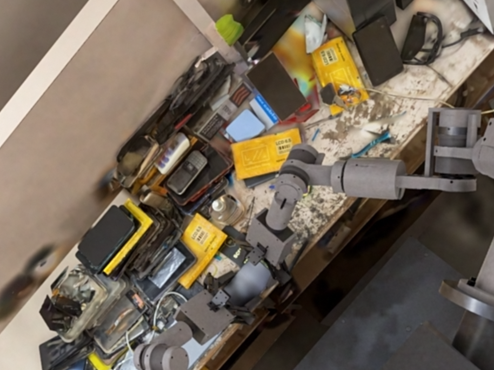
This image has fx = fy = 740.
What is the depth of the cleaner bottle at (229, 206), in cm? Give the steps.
True size ≈ 6.9 cm
Edge pixels: (215, 220), (237, 199)
Size in pixels = sqrt((237 - 215)^2 + (220 - 199)^2) = 30 px
Distance = focal length * true size / size in pixels = 740 * 6.9 / 30 = 170.2 cm
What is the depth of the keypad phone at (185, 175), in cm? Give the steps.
True size ≈ 11.0 cm
Edge pixels: (172, 190), (203, 155)
Size in pixels = sqrt((203 - 172)^2 + (190 - 155)^2) = 47 px
Distance = focal length * true size / size in pixels = 740 * 11.0 / 47 = 173.2 cm
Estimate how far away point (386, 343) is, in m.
1.903
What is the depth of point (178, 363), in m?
1.438
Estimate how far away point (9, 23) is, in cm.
223.7
